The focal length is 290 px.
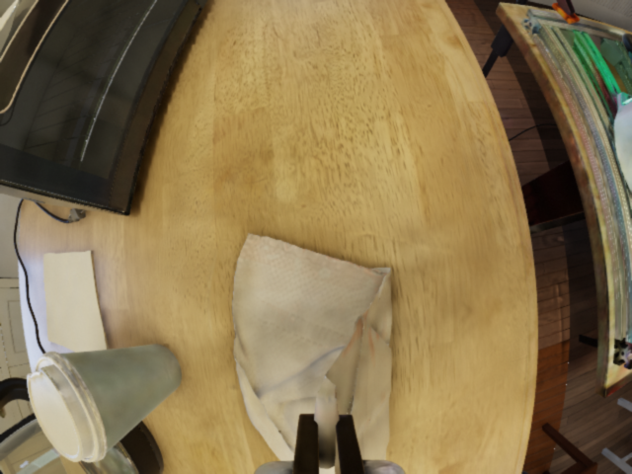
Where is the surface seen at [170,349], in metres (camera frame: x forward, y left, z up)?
(0.261, 0.154, -0.118)

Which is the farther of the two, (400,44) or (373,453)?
(400,44)

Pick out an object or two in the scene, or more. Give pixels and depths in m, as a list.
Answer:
- white paper (82, 309): 0.281 m
- green cup (130, 394): 0.169 m

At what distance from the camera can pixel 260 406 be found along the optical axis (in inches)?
9.22

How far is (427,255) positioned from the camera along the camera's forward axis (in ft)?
0.758

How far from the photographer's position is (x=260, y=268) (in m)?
0.249

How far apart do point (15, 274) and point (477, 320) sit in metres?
1.623

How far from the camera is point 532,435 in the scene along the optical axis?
2.922 ft

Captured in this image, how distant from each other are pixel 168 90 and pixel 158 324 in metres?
0.281

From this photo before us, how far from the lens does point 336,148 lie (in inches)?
9.96

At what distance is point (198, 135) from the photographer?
280 mm

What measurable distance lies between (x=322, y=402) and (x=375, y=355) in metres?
0.090

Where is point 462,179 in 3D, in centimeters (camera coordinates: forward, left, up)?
(23.2, -13.2, 5.2)

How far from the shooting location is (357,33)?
0.865 ft

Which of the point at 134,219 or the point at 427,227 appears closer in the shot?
the point at 427,227

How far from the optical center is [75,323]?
28.2 cm

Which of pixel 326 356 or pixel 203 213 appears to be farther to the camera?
pixel 203 213

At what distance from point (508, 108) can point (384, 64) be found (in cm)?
128.3
